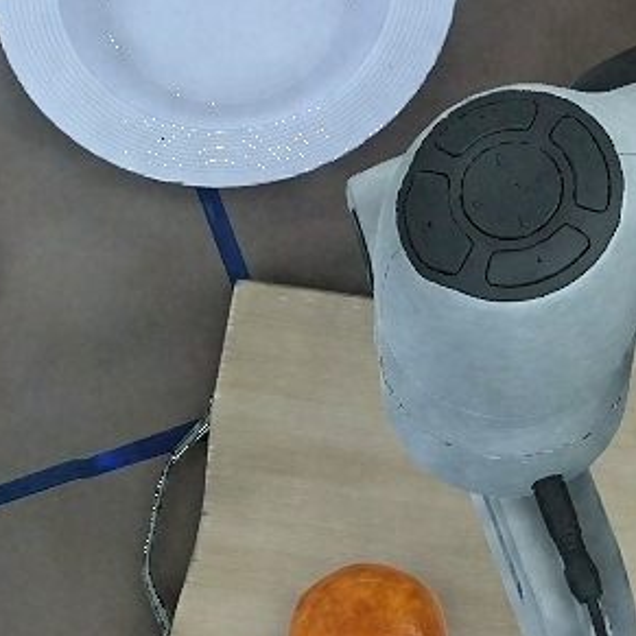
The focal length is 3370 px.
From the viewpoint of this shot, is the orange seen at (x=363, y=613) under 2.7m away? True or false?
true
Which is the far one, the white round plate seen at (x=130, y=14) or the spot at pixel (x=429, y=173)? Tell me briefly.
The white round plate seen at (x=130, y=14).
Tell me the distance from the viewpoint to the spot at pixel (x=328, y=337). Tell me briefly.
Estimated at 1.55m.
